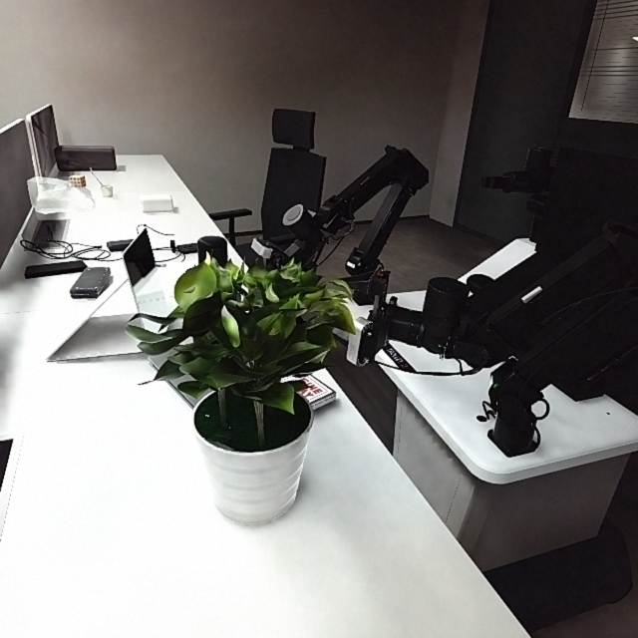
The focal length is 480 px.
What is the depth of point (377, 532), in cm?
63.6
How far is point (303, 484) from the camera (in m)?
0.706
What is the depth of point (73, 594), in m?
0.542
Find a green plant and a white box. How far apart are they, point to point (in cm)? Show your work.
Green plant: at (252, 421), depth ≈ 62.3 cm
White box: at (159, 206), depth ≈ 209.3 cm
Offset across the image ≈ 86.2 cm
Depth offset = 209.3 − 62.3 = 147.0 cm
Straight-line distance = √(offset across the image² + depth offset²) = √(86.2² + 147.0²) = 170.4 cm
